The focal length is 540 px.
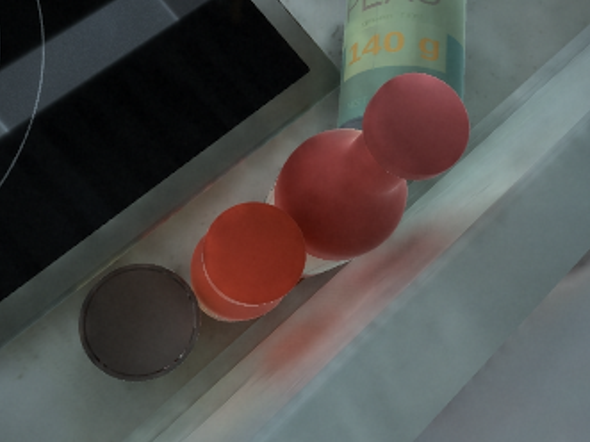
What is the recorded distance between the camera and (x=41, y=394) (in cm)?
16.4

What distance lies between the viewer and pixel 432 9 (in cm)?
16.7

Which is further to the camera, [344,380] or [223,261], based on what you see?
[223,261]

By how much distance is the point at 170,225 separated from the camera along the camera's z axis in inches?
7.12

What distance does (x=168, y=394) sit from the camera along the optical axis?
171 mm

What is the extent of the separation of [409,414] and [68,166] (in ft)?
0.45

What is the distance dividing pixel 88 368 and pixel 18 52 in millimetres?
104

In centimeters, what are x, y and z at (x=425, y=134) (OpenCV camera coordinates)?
(2.1, -1.4, 8.5)

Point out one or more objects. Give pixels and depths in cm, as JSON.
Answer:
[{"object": "small container", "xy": [145, 300], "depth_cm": 12.9}, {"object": "red-orange bottle", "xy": [236, 243], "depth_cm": 10.5}, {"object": "red bottle", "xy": [410, 139], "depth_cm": 8.5}]

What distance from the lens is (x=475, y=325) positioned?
8.8 cm

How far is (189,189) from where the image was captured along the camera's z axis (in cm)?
18.0

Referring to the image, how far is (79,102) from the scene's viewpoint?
7.03 inches

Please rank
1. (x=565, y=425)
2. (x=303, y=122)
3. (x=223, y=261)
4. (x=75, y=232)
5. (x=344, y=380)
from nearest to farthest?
1. (x=565, y=425)
2. (x=344, y=380)
3. (x=223, y=261)
4. (x=75, y=232)
5. (x=303, y=122)

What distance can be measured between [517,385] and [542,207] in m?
0.04

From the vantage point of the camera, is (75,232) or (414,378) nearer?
(414,378)

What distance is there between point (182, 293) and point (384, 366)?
0.06 meters

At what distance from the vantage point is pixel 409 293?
8.8 cm

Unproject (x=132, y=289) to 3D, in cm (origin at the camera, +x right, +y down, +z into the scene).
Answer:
(-3.9, 1.6, 12.9)
